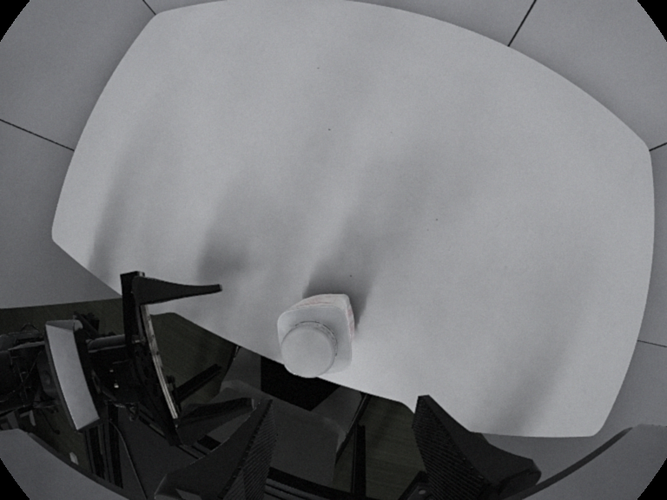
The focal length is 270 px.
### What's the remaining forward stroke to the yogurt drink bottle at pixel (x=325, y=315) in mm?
89 mm

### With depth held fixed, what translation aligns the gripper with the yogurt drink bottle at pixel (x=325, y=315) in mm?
left: 13 mm, up: 17 mm

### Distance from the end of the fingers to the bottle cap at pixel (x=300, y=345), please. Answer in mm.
71 mm

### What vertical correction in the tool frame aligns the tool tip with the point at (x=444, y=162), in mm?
up: 155 mm

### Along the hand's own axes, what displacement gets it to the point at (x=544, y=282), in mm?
right: 269 mm, up: 11 mm, forward: 166 mm

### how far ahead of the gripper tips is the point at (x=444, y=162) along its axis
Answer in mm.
212 mm

